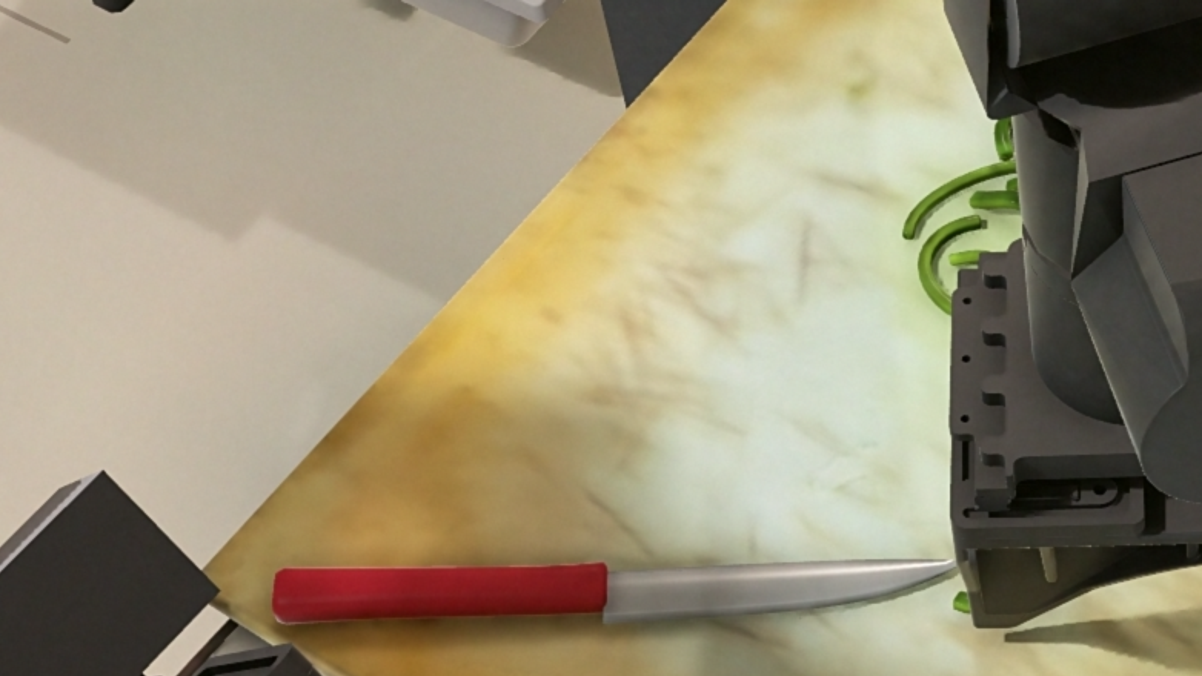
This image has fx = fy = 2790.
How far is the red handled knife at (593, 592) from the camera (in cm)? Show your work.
Real span ≈ 19.4 cm
Endpoints: (272, 596), (906, 589)
Span in pixels = √((906 - 272)² + (596 - 589)²) = 634 px
Distance = focal length × real span / span in pixels = 2790 × 19.4 / 634 = 85.4 cm
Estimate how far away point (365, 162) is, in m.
2.403
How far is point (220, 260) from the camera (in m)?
2.367
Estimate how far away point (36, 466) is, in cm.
227.1
